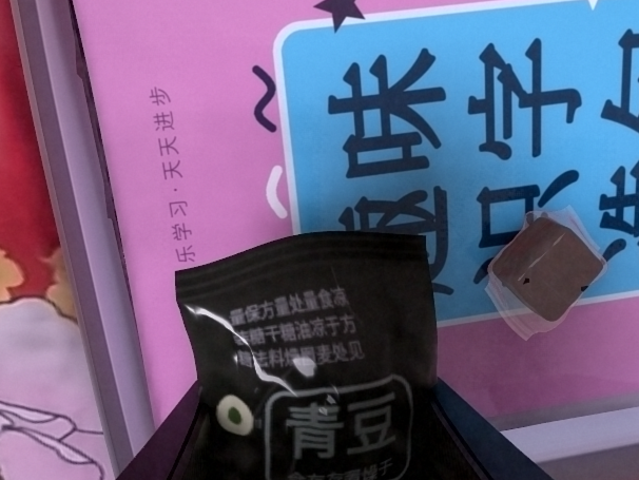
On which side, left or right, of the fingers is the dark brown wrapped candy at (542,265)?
Right, as far as I can tell.
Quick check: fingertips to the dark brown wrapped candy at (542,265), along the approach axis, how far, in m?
I'd say 0.064 m.
